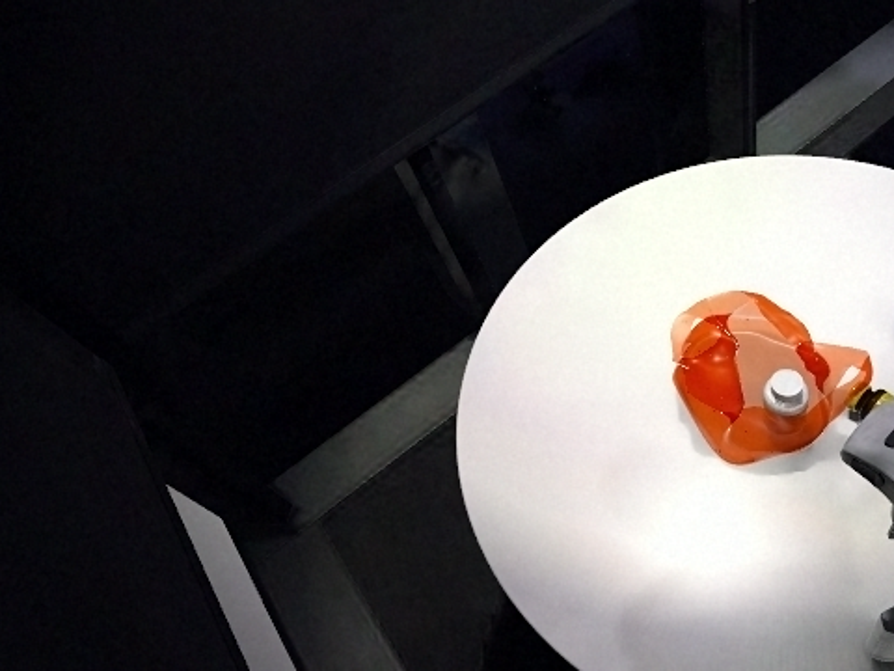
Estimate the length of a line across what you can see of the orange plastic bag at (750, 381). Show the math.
True span ≈ 22.2 cm
Edges: (670, 338), (830, 424)
Span in pixels = √((830 - 670)² + (424 - 338)²) = 182 px
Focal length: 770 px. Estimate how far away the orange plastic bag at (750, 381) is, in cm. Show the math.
Distance = focal length × true span / span in pixels = 770 × 22.2 / 182 = 93.9 cm
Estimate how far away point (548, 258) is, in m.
1.274
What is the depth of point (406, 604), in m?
2.090
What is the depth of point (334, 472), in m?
2.355
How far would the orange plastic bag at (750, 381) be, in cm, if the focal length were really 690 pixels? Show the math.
Distance = focal length × true span / span in pixels = 690 × 22.2 / 182 = 84.2 cm
